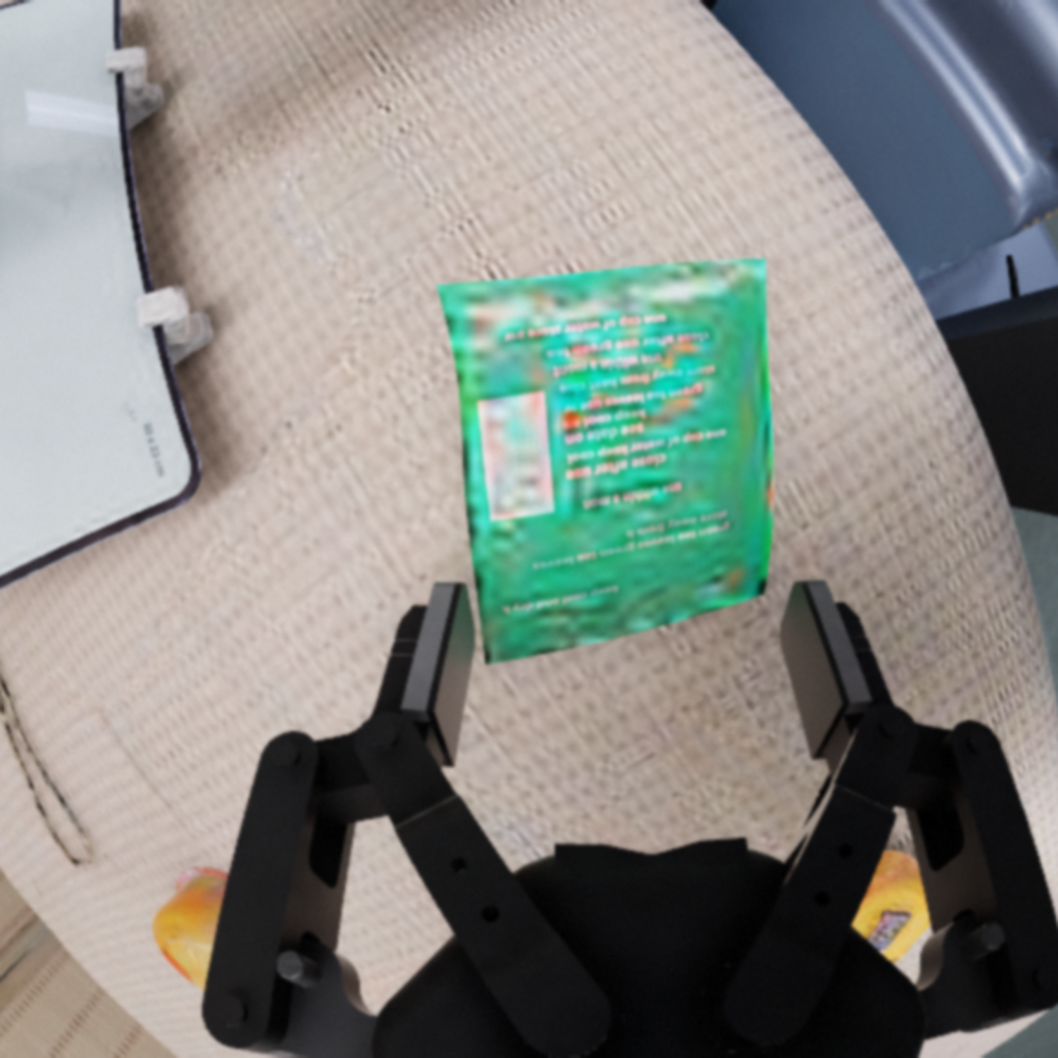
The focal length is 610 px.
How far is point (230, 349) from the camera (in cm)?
21.5
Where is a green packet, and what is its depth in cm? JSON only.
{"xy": [566, 410], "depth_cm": 13.6}
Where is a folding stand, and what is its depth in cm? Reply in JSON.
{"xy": [193, 329], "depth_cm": 20.0}
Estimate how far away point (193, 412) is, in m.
0.219
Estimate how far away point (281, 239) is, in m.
0.209
